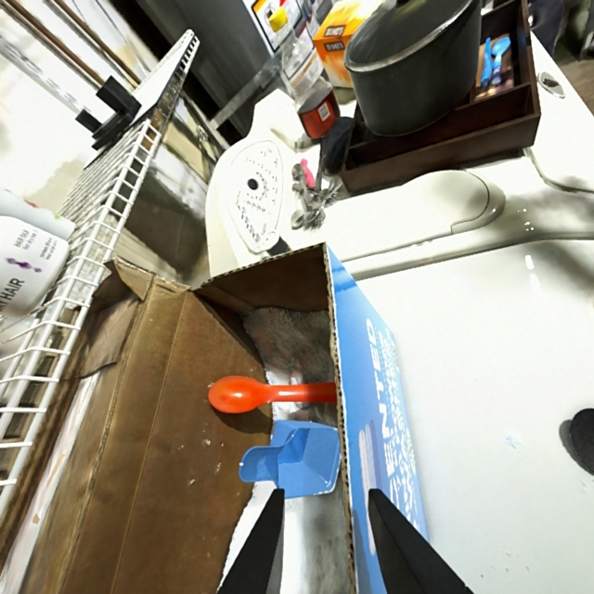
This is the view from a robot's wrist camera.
which one closer to gripper, the orange spoon seen at x=236, y=394 or point x=466, y=345?
=> the orange spoon seen at x=236, y=394
Would the gripper still be short of point x=593, y=283 after advancing 30 cm in the direction it points? True or false?
=> false
How far must the jaws travel forward to reach the level of point x=367, y=227?
=> 38.2 cm
